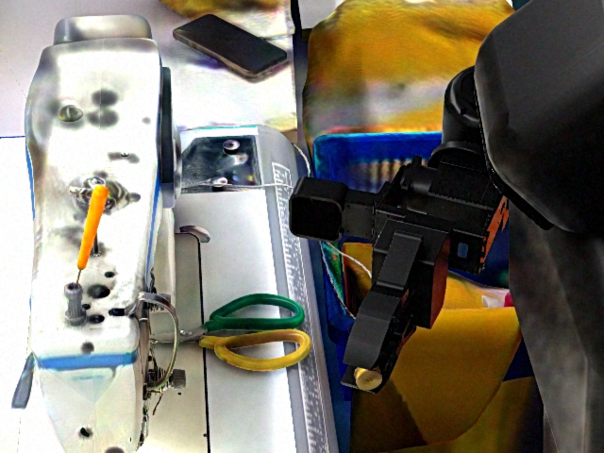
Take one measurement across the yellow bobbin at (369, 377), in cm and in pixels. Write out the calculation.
Real span ≈ 2.1 cm
Edge pixels: (354, 378), (382, 377)
Span in pixels = sqrt((382 - 354)^2 + (378 - 377)^2) = 28 px
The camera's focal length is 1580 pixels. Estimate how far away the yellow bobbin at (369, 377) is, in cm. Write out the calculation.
Depth = focal length * real span / span in pixels = 1580 * 2.1 / 28 = 118.5 cm
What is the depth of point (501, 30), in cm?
103.3
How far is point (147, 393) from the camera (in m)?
1.34
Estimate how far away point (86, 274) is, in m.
1.34
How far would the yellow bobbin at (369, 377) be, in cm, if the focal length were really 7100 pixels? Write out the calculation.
Depth = focal length * real span / span in pixels = 7100 * 2.1 / 28 = 532.5 cm
